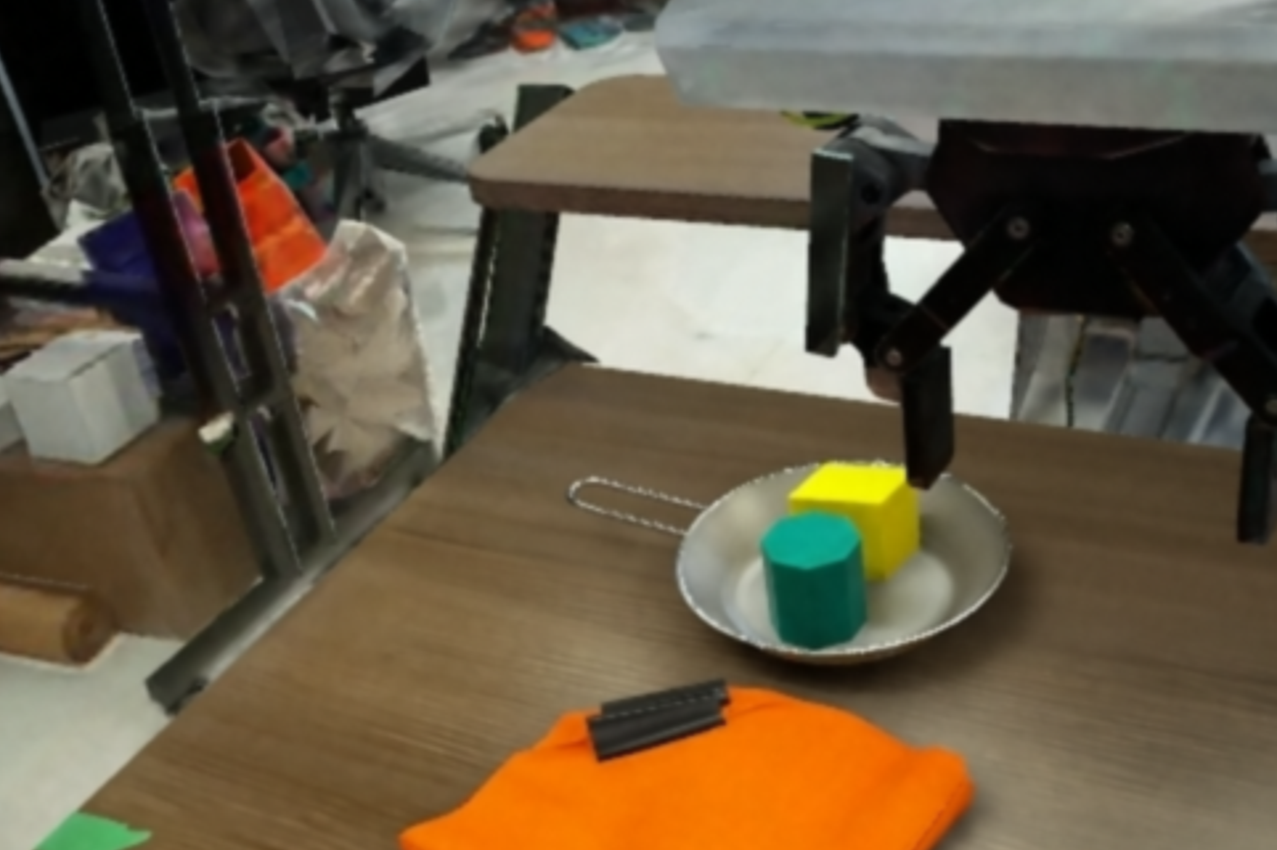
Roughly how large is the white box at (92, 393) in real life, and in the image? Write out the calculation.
True size ≈ 15.0 cm
Opposite edges: (21, 422), (140, 375)
Size in pixels = √((140 − 21)² + (422 − 375)²) = 128 px
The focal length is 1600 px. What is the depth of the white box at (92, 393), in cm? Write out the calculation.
Distance = focal length × true size ÷ size in pixels = 1600 × 15.0 ÷ 128 = 187.5 cm
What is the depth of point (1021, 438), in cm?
74.5
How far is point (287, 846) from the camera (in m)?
0.608
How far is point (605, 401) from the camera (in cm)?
84.0
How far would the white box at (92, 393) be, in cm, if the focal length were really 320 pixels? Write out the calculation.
Distance = focal length × true size ÷ size in pixels = 320 × 15.0 ÷ 128 = 37.5 cm
